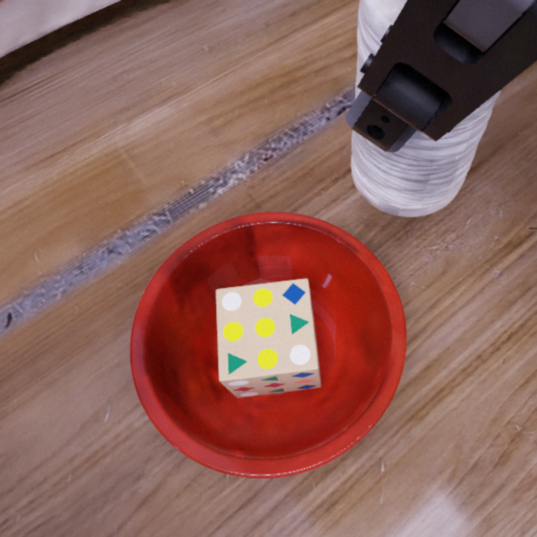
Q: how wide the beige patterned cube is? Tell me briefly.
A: roughly 0.056 m
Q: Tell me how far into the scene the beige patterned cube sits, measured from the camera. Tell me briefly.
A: The camera is 0.295 m from the beige patterned cube.
